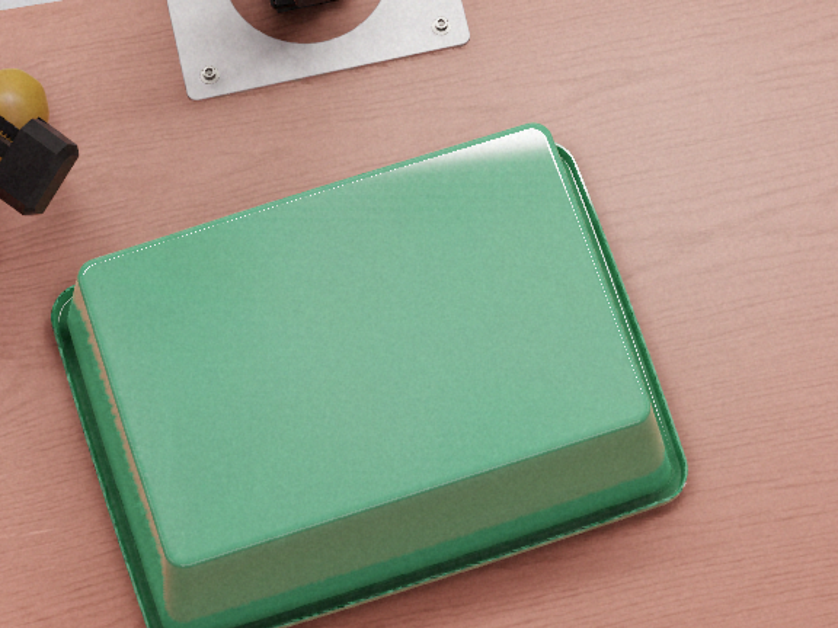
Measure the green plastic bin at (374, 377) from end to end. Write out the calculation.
Real span ≈ 41.2 cm
Opposite edges: (96, 473), (630, 302)
Span in the image = √((630 - 96)² + (473 - 302)²) = 561 px
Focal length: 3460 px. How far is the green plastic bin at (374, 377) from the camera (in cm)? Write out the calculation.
Depth = focal length × real span / span in the image = 3460 × 41.2 / 561 = 254.1 cm
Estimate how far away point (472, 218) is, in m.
2.45
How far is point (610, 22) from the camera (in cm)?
263.1
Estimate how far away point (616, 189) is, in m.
2.59
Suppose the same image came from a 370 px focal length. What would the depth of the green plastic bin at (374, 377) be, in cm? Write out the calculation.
Depth = focal length × real span / span in the image = 370 × 41.2 / 561 = 27.2 cm
